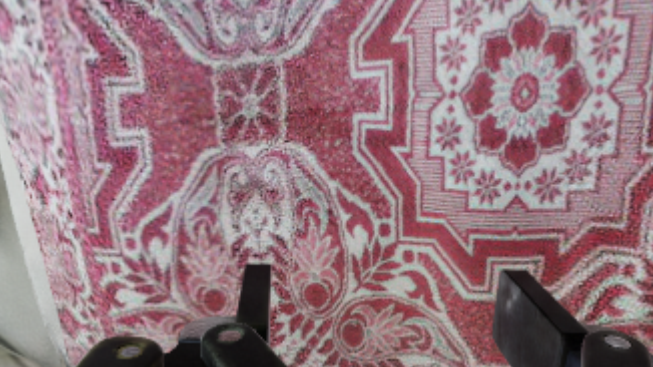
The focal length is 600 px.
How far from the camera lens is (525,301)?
148 millimetres

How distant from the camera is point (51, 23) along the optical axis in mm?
266

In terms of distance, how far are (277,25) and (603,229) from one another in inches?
6.95

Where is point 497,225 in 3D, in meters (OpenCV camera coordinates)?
(0.080, 0.020, 0.288)

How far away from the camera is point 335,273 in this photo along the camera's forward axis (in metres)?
0.314

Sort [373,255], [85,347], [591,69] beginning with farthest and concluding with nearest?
[85,347]
[373,255]
[591,69]

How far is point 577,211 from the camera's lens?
281 millimetres

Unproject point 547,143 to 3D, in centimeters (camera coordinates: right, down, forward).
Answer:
(9.7, -1.7, 27.2)

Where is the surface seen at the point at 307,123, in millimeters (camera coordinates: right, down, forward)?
(-10, -29, 290)

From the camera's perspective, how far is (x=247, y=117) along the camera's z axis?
28.5cm

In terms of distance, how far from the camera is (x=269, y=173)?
294mm

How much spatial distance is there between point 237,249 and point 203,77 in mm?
89

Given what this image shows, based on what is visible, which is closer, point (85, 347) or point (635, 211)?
point (635, 211)

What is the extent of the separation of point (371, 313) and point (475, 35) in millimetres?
152

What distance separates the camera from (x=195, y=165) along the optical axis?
11.18 inches

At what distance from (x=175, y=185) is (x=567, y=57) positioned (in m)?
0.184

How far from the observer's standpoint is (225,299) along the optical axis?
31.6 cm

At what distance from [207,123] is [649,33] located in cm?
19.1

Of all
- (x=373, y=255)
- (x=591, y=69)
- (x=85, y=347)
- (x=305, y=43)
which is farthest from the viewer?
(x=85, y=347)

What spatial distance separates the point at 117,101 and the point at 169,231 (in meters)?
0.069

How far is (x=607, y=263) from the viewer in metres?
0.286

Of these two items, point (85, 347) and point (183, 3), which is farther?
point (85, 347)
